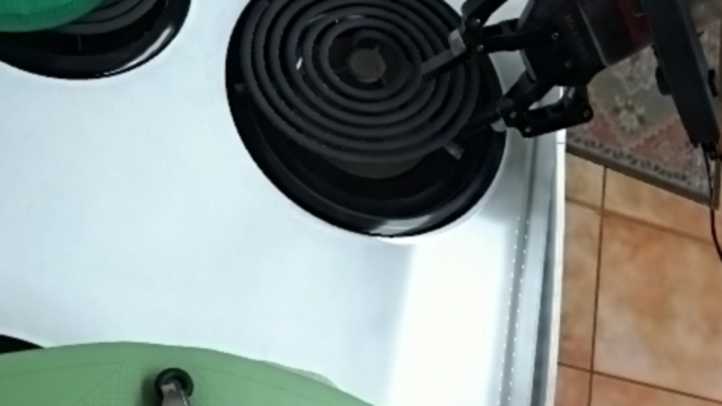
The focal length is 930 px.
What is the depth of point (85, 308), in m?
0.648
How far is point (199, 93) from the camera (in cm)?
71.8
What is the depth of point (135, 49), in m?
0.700
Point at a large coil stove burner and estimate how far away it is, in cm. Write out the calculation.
Position in the image: (370, 59)
Edges: (240, 52), (477, 83)
Apparent size = sqrt((477 - 240)^2 + (83 - 52)^2) = 239 px
Physical size: about 18.9 cm
Depth = focal length * physical size / apparent size = 930 * 18.9 / 239 = 73.5 cm
